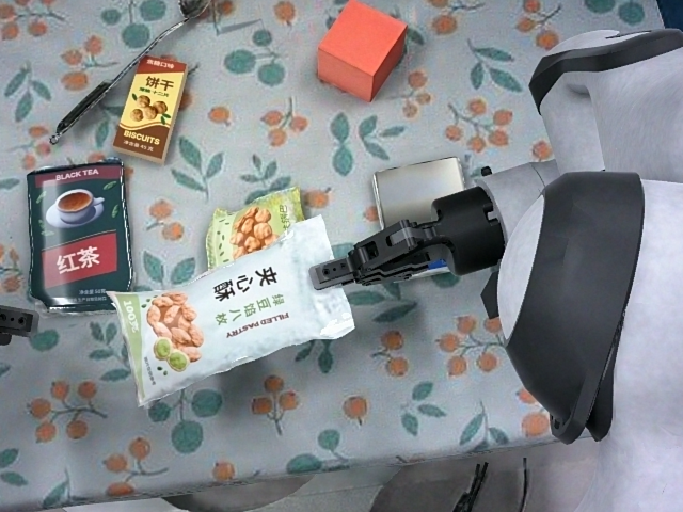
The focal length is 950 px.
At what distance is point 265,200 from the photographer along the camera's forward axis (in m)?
1.03

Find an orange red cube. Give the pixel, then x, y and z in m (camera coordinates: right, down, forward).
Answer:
[361,44], at (0.022, -0.231, 1.036)

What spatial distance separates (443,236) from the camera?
838 mm

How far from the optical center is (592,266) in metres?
0.38

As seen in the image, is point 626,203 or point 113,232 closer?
point 626,203

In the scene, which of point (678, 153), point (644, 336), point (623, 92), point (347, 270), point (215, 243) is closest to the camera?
point (644, 336)

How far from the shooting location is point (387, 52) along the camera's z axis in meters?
1.03

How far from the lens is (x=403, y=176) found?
1.05m

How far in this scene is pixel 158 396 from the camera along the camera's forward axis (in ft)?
2.80

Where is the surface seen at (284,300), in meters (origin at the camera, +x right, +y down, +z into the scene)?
(-0.052, 0.040, 0.859)

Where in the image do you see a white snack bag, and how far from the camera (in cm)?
[189, 322], 84.3 cm

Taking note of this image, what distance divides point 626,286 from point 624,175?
0.191ft

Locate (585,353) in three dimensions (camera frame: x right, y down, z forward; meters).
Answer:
(0.098, 0.039, 0.381)

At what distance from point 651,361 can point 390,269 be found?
48.4cm

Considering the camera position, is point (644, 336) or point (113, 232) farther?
point (113, 232)

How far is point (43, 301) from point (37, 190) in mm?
126

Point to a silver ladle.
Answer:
(196, 9)

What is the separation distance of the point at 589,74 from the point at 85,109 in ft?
1.98

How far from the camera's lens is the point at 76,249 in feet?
3.36

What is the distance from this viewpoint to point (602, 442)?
0.41 metres
